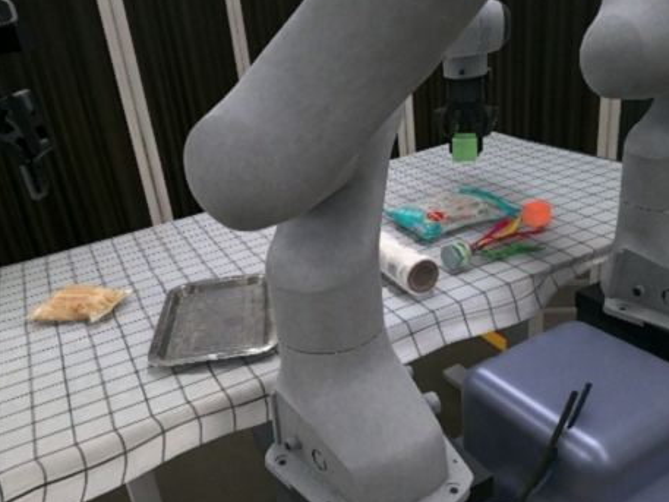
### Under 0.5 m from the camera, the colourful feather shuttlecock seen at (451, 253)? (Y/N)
N.

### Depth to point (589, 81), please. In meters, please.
0.742

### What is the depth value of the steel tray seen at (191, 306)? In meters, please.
1.029

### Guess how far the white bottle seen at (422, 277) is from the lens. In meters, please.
0.977

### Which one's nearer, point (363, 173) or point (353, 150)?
point (353, 150)

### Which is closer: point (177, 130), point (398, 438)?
point (398, 438)

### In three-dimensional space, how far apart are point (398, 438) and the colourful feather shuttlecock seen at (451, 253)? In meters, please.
0.512

